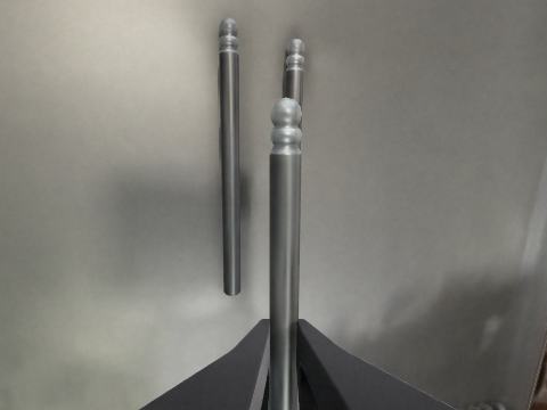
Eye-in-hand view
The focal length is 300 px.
> How far away does the metallic rod at (283, 169) sit from the point where this was shot? Tell me briefly.
In camera coordinates, the metallic rod at (283, 169) has a depth of 0.09 metres.
> Which lies at a shorter distance from the camera: point (83, 148) or point (515, 216)? Tell me briefly.
From the camera's viewpoint, the closer of point (83, 148) and point (515, 216) is point (83, 148).
> Check which of point (49, 111) and point (482, 19) is farther from the camera. Tell me briefly.
Comparing point (49, 111) with point (482, 19), the object at greater depth is point (482, 19).
> Guess how far point (24, 207) is from the lens. Tell me briefly.
From the lens, point (24, 207) is about 0.14 metres away.
> Depth-wise, point (38, 72) or point (59, 327): which comes first? Tell me briefly.
Measured from the camera, the closer of point (38, 72) and point (59, 327) is point (38, 72).
> What distance is there between the metallic rod at (283, 169) and point (482, 19)? Tell me briefly.
The actual distance between the metallic rod at (283, 169) and point (482, 19) is close to 0.20 metres.
> Can you estimate how far point (83, 148) is from point (24, 207)? Tell me briefly.
In the real scene, point (24, 207) and point (83, 148) are separated by 0.04 metres, point to point.
> Between point (515, 216) and point (49, 111), how far is it? Tell me briefly.
The segment joining point (49, 111) and point (515, 216) has a length of 0.31 metres.
